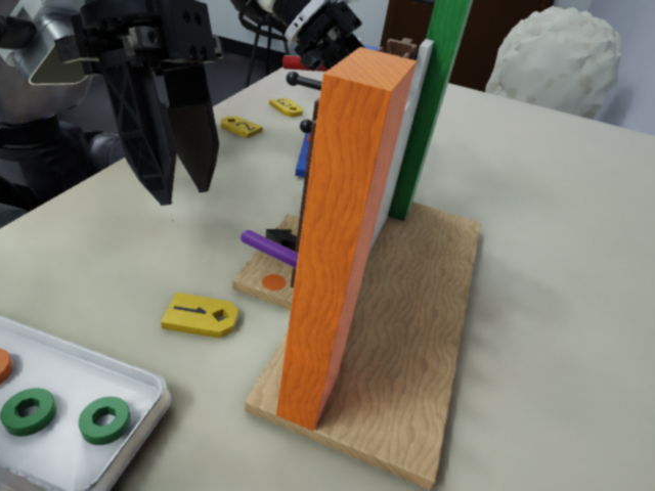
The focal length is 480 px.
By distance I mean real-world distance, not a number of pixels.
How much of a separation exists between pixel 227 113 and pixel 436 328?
19.72 inches

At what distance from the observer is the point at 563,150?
0.82m

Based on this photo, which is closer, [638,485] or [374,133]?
[374,133]

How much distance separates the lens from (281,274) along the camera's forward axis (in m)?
0.44

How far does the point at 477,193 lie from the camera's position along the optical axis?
651 mm

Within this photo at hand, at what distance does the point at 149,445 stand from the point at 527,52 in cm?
141.6

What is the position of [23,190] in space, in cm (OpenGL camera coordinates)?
(-40.9, 7.3, -63.6)

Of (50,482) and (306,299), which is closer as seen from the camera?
(306,299)

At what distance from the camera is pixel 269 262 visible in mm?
451

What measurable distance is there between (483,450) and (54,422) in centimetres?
29.2

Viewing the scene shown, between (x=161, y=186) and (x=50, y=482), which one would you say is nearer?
(x=161, y=186)

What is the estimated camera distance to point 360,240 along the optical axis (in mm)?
234

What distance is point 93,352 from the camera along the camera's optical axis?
0.33 meters

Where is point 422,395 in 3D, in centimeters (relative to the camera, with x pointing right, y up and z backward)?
(7.0, -11.2, -35.5)

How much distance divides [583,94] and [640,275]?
1.00 m

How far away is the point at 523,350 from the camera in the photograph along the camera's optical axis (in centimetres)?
42.7

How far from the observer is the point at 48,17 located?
0.810ft
